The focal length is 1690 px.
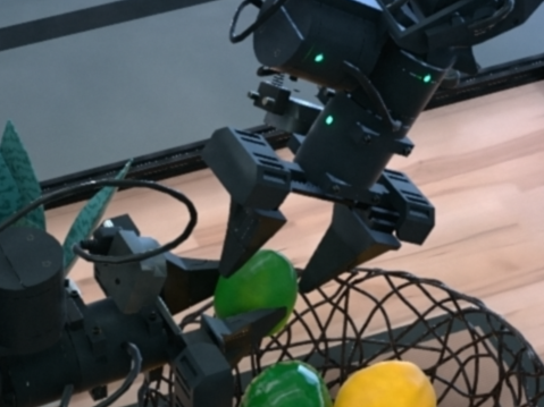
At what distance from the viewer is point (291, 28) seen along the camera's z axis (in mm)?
1056

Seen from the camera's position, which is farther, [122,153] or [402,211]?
[122,153]

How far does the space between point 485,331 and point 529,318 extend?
45 mm

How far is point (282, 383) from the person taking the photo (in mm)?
1281

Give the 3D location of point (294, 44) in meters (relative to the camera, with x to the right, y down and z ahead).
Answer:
(0.014, -0.099, 1.049)

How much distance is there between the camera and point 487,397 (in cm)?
132.0

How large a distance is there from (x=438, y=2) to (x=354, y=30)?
0.183 ft

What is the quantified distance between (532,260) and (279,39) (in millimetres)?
525

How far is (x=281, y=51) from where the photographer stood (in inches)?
41.70

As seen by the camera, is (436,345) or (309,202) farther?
(309,202)

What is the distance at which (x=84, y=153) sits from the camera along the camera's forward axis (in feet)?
9.544

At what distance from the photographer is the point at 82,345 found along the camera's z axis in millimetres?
1125

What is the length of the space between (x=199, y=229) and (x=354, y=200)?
0.408 m

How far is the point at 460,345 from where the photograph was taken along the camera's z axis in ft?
4.675

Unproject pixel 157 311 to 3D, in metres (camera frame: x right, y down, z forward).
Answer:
(-0.079, 0.074, 1.166)

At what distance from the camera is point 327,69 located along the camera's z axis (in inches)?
42.00

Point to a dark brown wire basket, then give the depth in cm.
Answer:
(258, 353), 134.3 cm

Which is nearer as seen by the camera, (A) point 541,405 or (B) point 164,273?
(B) point 164,273
